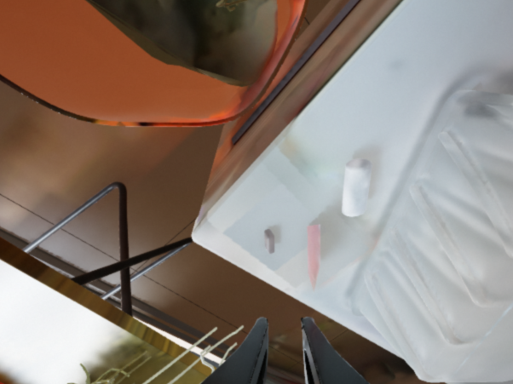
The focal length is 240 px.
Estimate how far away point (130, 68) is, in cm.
49.4
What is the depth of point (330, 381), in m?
0.072
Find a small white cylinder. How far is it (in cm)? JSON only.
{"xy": [354, 201], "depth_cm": 18.3}
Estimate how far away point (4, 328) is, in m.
0.217
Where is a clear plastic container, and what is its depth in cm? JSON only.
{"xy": [480, 299], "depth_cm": 13.7}
